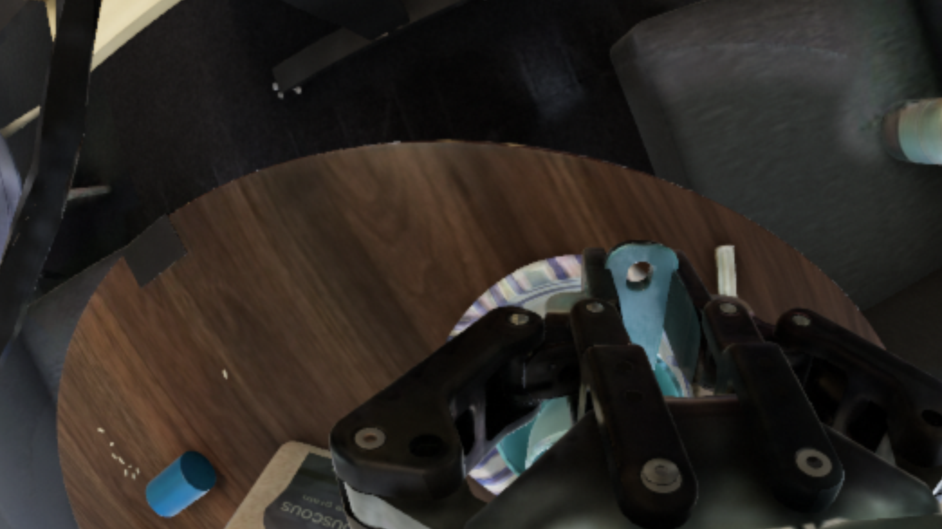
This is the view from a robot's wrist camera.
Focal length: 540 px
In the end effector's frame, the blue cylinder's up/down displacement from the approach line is 0.174 meters down.
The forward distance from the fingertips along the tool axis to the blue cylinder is 0.041 meters.
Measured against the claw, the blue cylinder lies left.
